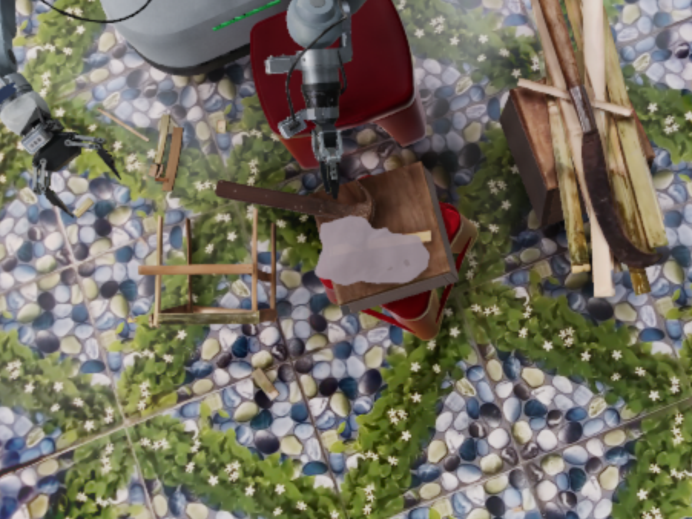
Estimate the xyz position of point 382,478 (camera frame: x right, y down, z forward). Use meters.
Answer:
(0.086, 0.485, 1.924)

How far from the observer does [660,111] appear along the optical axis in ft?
6.358

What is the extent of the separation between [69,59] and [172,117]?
0.311 m

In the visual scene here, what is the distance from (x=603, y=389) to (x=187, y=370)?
3.104ft

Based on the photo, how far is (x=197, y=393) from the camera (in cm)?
203.2

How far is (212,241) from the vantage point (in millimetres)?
2084

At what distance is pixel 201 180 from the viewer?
2113 mm

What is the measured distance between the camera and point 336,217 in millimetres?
1614

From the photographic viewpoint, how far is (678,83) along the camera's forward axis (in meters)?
1.940

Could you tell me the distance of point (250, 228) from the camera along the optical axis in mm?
2072

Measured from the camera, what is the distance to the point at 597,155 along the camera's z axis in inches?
65.02

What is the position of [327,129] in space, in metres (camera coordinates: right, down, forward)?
(-0.028, -0.220, 1.478)

